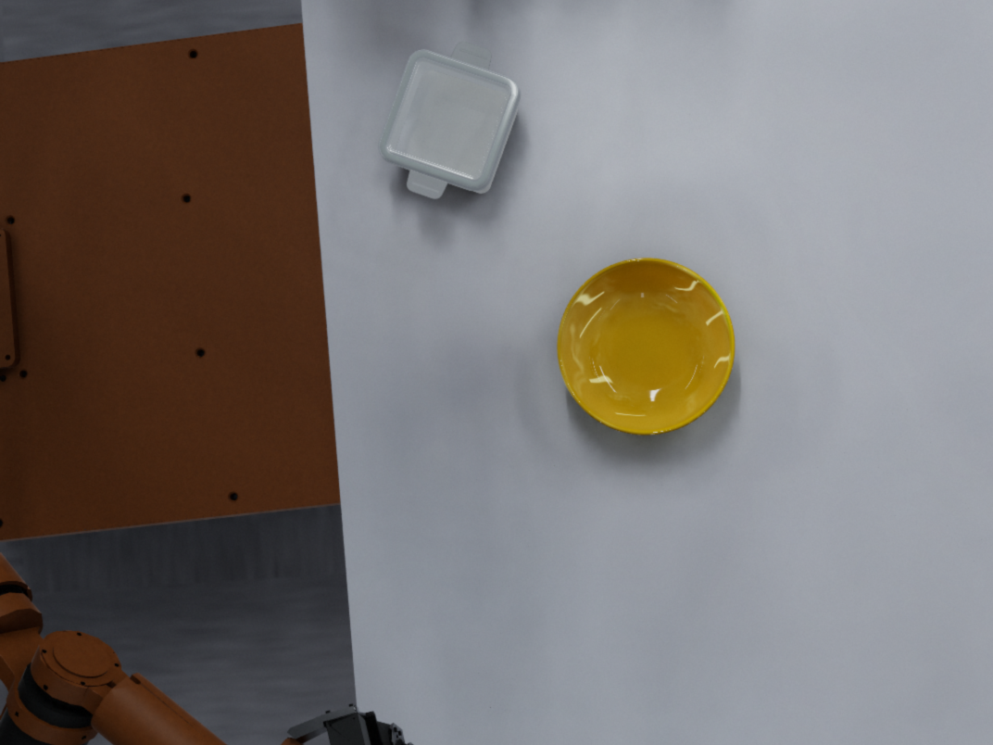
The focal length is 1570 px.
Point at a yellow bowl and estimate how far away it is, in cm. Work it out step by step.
Position in the image: (672, 351)
Edges: (583, 409), (708, 283)
Apparent size = sqrt((708 - 583)**2 + (409 - 283)**2) = 177 px
Physical size ~ 15.0 cm
Depth = focal length * physical size / apparent size = 1570 * 15.0 / 177 = 133.1 cm
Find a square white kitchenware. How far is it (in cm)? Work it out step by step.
Position in the image: (446, 95)
Edges: (422, 195), (476, 45)
Apparent size = sqrt((476 - 422)**2 + (195 - 45)**2) = 159 px
Physical size ~ 13.7 cm
Depth = focal length * physical size / apparent size = 1570 * 13.7 / 159 = 135.3 cm
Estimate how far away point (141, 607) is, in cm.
217.5
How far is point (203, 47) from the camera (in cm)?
190.4
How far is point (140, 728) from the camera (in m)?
1.13
